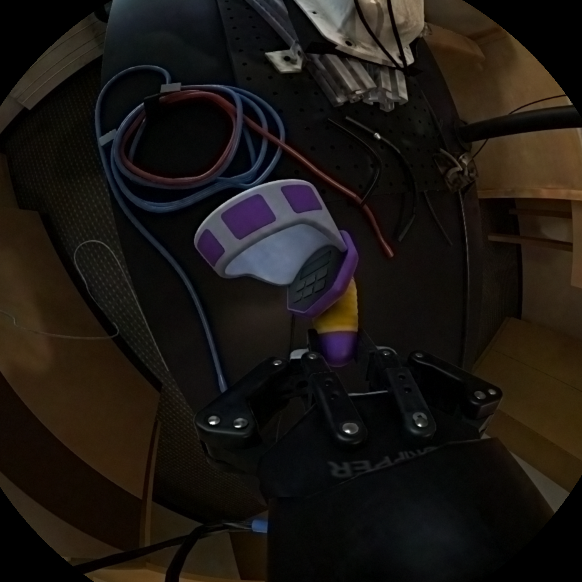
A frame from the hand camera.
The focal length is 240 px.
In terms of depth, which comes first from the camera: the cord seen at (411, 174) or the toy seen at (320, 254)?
The toy
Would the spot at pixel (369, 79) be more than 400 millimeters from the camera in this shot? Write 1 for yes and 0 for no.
0
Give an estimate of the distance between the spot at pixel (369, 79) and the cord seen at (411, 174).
136 millimeters
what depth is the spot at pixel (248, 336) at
261 millimeters
